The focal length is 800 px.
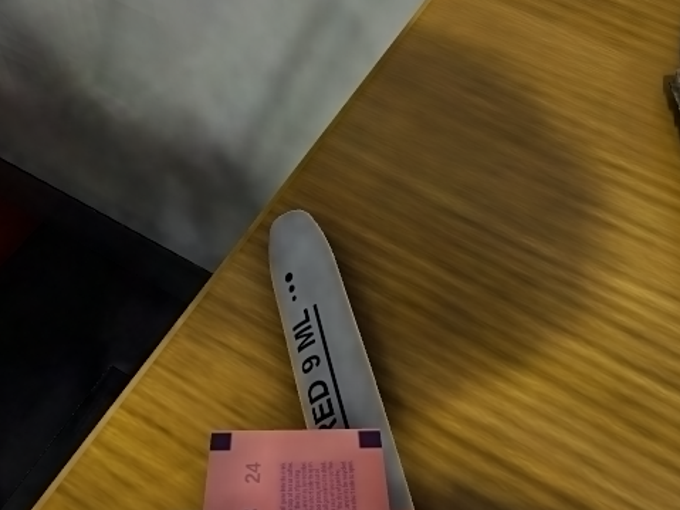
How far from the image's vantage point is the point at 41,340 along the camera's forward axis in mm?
1061

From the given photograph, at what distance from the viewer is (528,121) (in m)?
0.260

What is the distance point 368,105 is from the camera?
10.22 inches

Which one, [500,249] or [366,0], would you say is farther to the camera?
[366,0]

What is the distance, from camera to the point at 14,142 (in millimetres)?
1006

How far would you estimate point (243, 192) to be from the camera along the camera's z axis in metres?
0.810

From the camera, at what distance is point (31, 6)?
0.750 m

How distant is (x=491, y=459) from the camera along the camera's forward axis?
201 mm

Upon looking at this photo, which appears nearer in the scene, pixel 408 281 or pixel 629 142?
pixel 408 281

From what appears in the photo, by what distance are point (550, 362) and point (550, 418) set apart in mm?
16

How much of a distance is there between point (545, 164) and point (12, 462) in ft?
2.973

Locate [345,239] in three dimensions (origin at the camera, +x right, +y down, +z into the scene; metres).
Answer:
(0.001, -0.004, 0.232)

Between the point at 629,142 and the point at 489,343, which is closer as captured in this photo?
the point at 489,343

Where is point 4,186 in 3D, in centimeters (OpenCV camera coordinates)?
(-48.3, -9.8, 113.2)

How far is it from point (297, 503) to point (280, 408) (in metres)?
0.058

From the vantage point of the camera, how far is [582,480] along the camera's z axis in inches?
7.87

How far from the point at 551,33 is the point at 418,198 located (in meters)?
0.085
